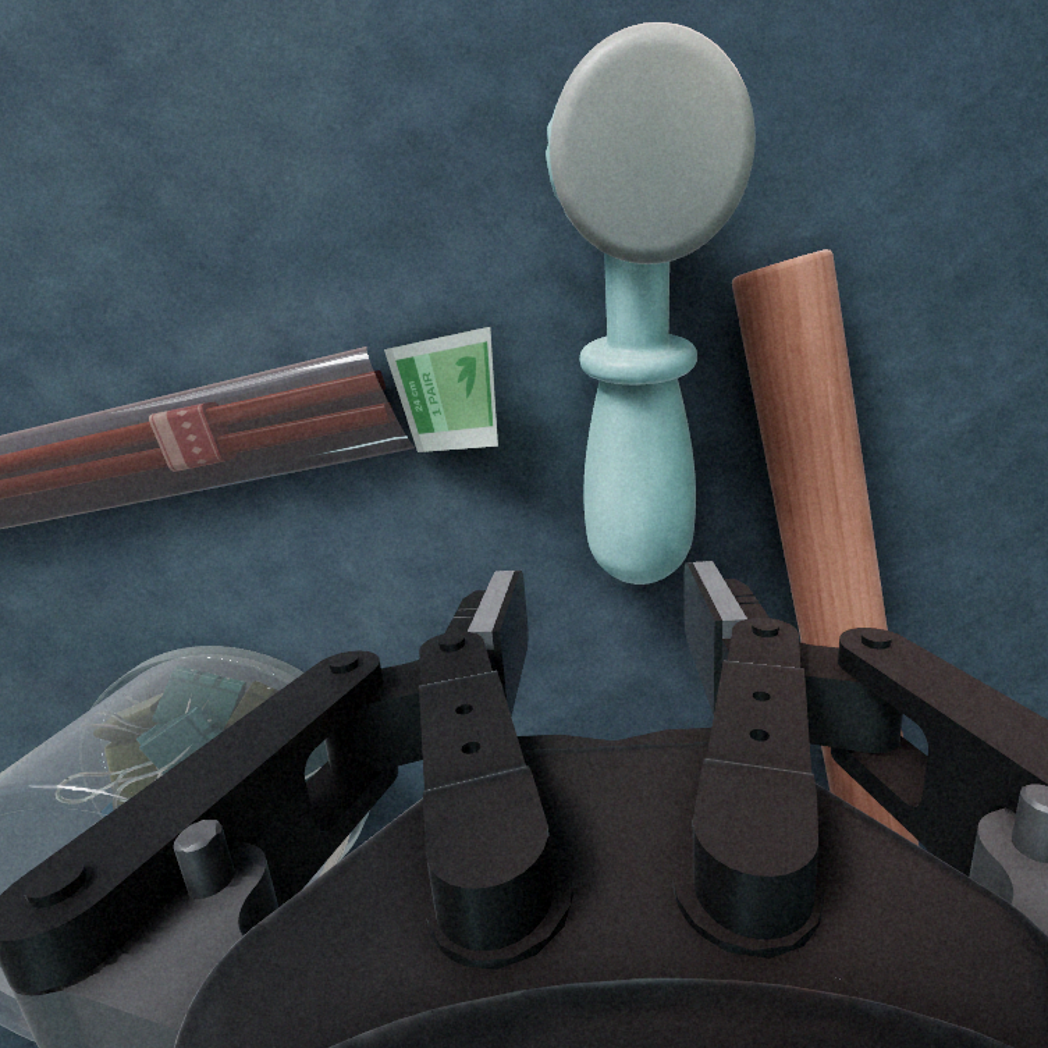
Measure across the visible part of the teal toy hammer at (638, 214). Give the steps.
Actual size: about 11.0 cm
Edges: (587, 537), (669, 23)
Size in pixels = sqrt((669 - 587)^2 + (537 - 23)^2) = 520 px
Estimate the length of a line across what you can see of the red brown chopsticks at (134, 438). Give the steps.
Actual size: about 2.8 cm
Edges: (128, 405), (147, 500)
Size in pixels = sqrt((147 - 128)^2 + (500 - 405)^2) = 97 px
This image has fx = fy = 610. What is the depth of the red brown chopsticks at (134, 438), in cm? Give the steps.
Depth = focal length * actual size / size in pixels = 610 * 2.8 / 97 = 17.6 cm
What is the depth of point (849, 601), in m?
0.173
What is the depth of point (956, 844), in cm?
8.9
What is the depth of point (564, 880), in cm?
6.4
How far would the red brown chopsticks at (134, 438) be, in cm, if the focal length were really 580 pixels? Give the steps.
Depth = focal length * actual size / size in pixels = 580 * 2.8 / 97 = 16.7 cm
